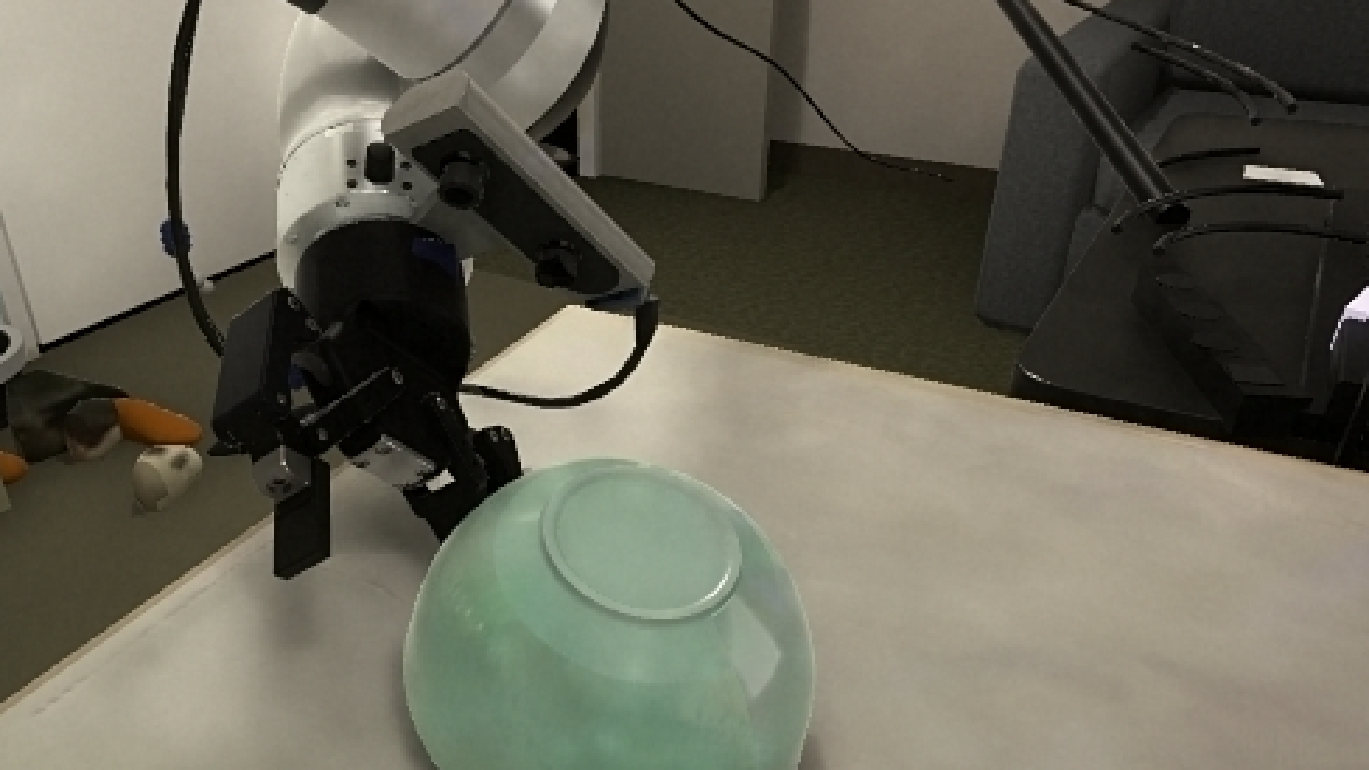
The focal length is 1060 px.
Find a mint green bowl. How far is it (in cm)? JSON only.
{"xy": [664, 634], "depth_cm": 31.8}
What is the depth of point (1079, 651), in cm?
42.0
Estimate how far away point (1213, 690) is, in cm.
39.9
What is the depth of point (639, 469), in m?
0.36
